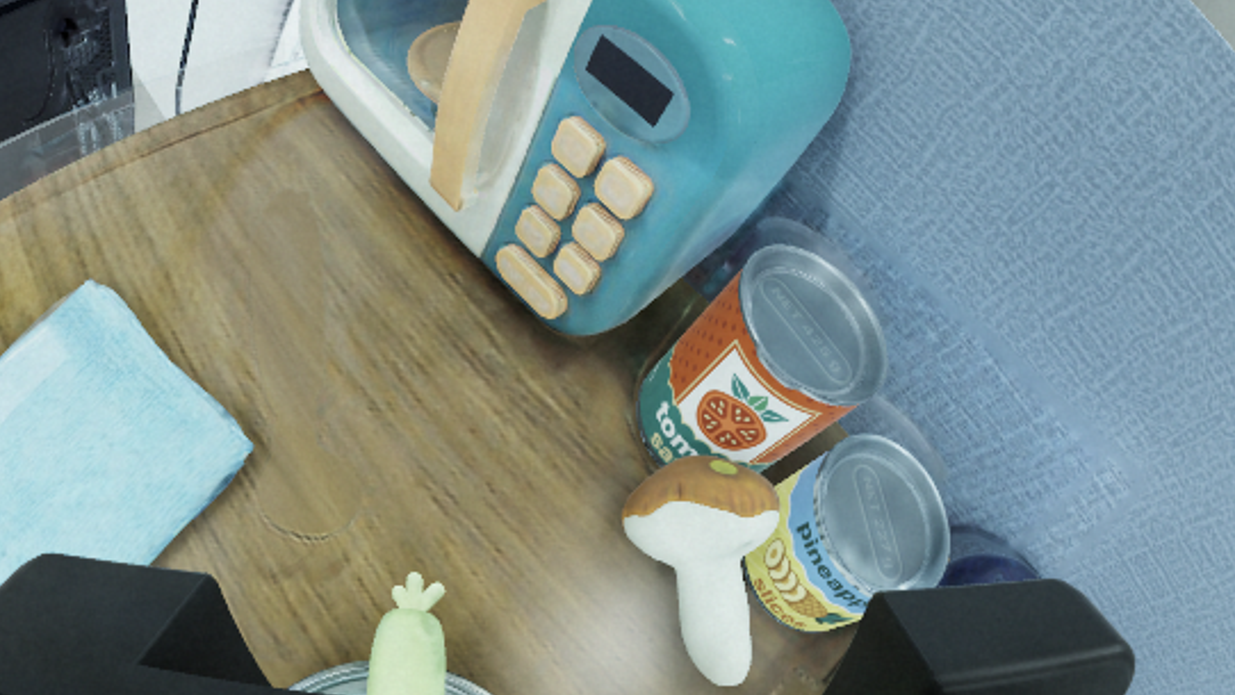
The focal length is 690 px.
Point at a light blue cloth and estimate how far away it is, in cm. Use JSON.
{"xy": [67, 393], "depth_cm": 20.3}
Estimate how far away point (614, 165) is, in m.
0.211
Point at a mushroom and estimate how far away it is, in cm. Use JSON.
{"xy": [718, 529], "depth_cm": 23.1}
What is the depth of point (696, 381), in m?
0.247
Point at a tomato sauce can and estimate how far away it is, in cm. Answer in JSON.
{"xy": [814, 342], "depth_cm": 23.4}
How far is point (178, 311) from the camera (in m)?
0.240
